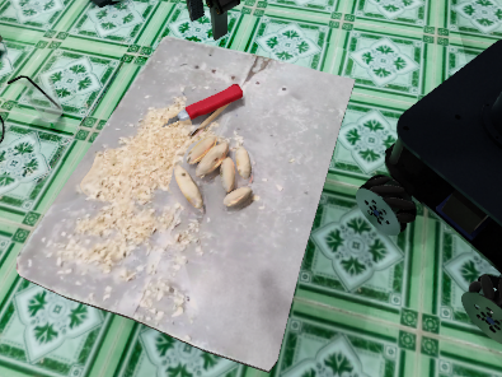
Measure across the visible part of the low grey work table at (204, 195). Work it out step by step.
Real span: about 49.5 cm
Opposite edges: (80, 161), (312, 226)
Span in pixels = sqrt((312 - 80)^2 + (226 - 161)^2) = 241 px
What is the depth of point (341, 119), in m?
1.001
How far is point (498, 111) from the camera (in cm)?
96.2
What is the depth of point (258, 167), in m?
0.933
